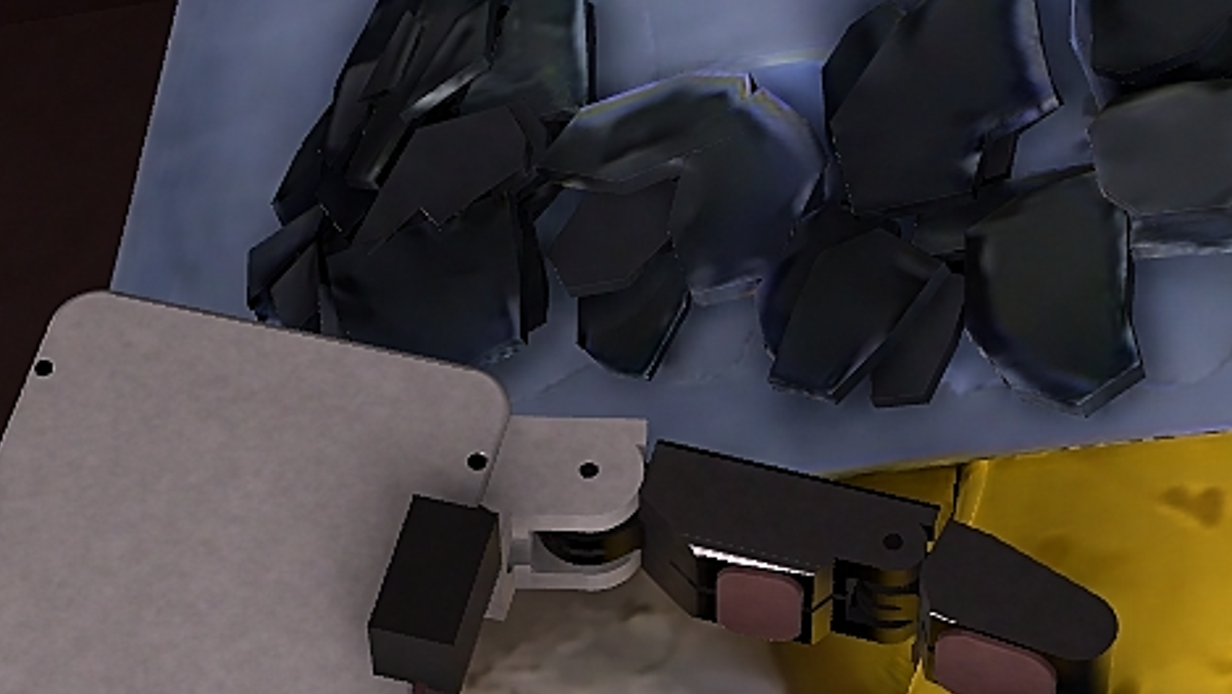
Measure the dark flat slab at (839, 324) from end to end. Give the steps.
Real span ≈ 5.4 cm
Edge pixels: (791, 392), (902, 239)
Span in pixels = √((902 - 791)² + (392 - 239)²) = 189 px
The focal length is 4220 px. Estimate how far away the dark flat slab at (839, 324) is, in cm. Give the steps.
Depth = focal length × real span / span in pixels = 4220 × 5.4 / 189 = 120.6 cm
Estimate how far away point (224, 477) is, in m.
1.087
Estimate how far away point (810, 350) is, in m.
1.181
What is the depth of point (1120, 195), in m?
1.148
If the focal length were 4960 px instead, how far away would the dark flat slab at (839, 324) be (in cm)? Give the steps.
Depth = focal length × real span / span in pixels = 4960 × 5.4 / 189 = 141.7 cm
